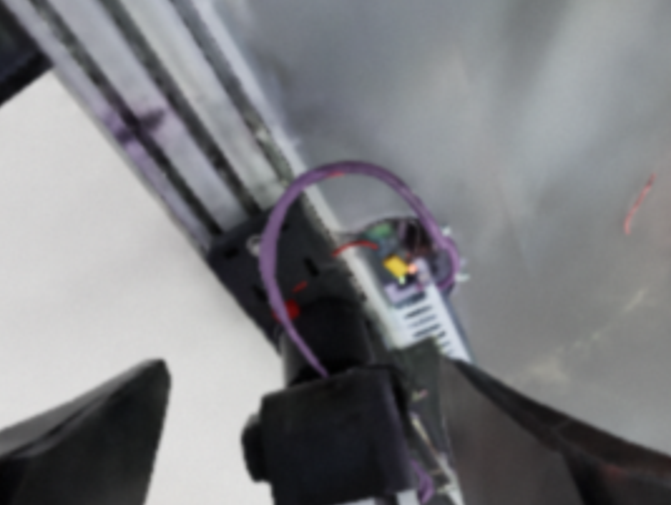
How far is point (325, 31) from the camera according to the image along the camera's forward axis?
283 mm

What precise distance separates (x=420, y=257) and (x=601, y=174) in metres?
0.124

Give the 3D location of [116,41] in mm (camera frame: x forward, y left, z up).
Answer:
(273, 115, 106)

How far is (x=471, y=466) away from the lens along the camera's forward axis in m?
0.117

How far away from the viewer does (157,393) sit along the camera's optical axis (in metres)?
0.133

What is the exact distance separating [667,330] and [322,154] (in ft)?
1.077

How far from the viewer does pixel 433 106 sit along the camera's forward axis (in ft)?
1.019

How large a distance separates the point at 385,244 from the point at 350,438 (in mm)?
167

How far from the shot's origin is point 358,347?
305mm

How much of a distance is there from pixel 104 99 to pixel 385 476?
249 mm

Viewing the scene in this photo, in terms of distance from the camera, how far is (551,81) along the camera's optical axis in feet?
1.026

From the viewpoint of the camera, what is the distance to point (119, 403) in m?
0.108

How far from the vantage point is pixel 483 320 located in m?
0.401

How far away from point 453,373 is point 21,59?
28.4 centimetres

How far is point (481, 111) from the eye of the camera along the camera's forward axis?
1.036 feet

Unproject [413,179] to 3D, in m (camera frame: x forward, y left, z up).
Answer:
(0.332, -0.047, 0.041)

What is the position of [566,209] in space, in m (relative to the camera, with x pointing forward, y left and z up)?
(0.358, -0.153, 0.023)
